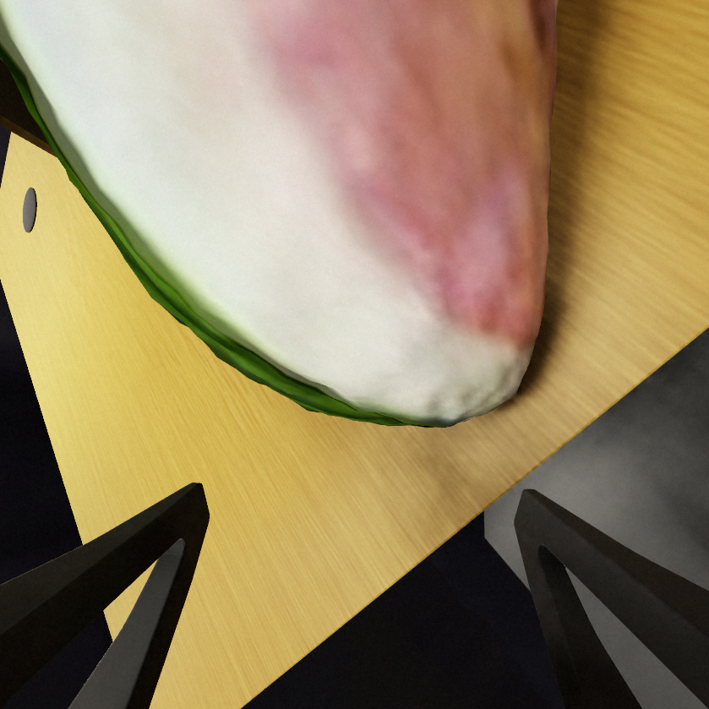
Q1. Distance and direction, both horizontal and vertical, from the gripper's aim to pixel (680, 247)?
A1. Right: 10.1 centimetres; up: 6.4 centimetres.

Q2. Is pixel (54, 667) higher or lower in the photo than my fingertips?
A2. Lower.

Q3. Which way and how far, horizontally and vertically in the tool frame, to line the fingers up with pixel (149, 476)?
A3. Left: 18.5 centimetres; down: 13.6 centimetres.

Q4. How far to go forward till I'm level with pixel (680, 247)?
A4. About 4.6 centimetres.

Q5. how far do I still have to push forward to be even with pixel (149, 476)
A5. About 16.7 centimetres.

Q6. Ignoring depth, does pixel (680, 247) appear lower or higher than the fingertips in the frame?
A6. Higher.

